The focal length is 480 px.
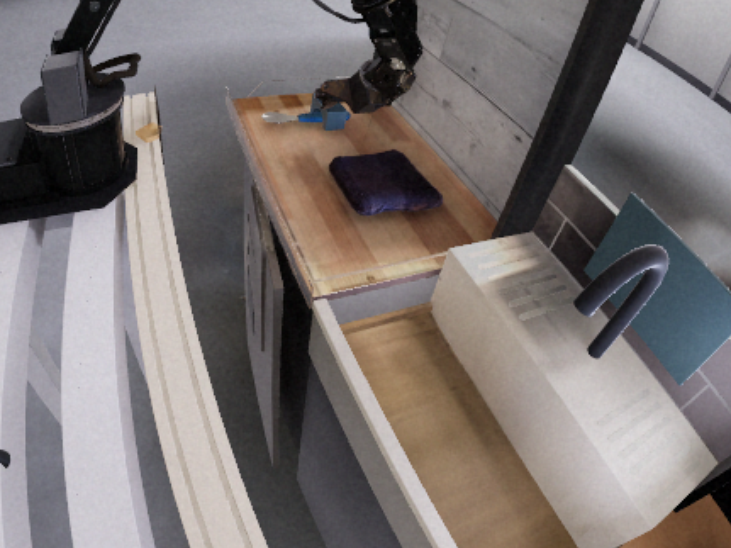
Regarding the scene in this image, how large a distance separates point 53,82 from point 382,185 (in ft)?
1.170

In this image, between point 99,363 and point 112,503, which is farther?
point 99,363

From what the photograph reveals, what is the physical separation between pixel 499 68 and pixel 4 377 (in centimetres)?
55.5

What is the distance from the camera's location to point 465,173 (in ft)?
1.967

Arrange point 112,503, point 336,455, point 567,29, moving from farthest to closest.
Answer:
1. point 336,455
2. point 567,29
3. point 112,503

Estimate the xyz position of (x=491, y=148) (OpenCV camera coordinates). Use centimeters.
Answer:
(14.9, -14.9, 54.4)

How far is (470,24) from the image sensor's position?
520mm

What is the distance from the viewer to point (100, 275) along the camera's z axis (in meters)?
0.328

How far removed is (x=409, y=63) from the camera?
1.482ft

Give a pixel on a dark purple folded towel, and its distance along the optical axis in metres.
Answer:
[379,187], 0.530 metres

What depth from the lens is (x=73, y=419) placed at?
0.248 meters

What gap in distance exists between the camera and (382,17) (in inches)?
16.30

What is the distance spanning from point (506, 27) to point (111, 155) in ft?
1.410

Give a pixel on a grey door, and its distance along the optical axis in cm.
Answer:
(265, 290), 52.2 cm

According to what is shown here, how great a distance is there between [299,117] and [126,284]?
1.051 feet

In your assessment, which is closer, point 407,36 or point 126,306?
point 407,36

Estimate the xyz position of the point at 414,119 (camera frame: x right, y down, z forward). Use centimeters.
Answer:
(7.1, -22.8, 68.0)

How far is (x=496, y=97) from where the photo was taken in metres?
0.514

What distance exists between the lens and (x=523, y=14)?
0.441m
